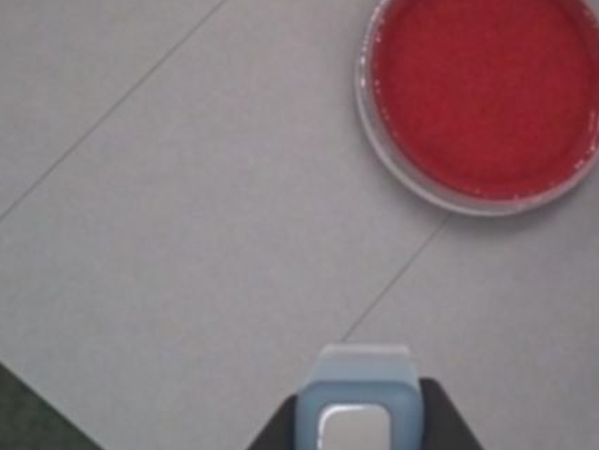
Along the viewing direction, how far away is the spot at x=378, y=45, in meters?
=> About 0.239 meters
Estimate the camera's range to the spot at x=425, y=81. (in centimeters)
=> About 24.3 centimeters
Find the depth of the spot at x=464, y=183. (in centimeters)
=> About 23.7 centimeters
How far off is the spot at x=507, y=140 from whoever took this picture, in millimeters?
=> About 243 millimeters
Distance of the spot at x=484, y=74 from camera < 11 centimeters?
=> No
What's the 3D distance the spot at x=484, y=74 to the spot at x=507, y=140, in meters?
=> About 0.021 meters
